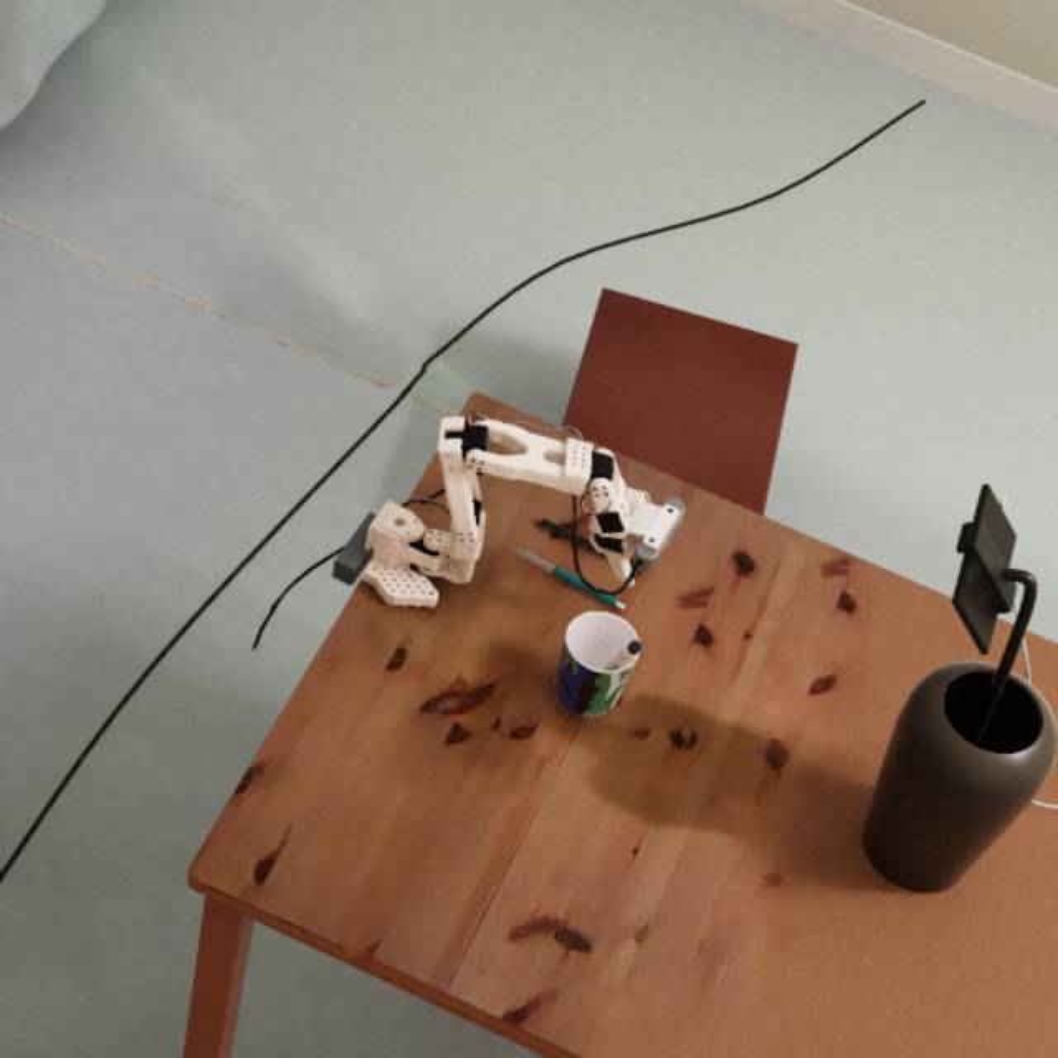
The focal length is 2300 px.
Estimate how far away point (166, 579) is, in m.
3.468
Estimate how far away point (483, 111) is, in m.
4.294
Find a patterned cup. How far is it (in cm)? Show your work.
Pixel: (582, 688)
Opposite edges: (584, 715), (609, 613)
Size in pixels = √((609 - 584)² + (715 - 613)²) = 105 px
True size ≈ 11.5 cm
Distance = focal length × true size / size in pixels = 2300 × 11.5 / 105 = 251.9 cm
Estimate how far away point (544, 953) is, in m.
2.328
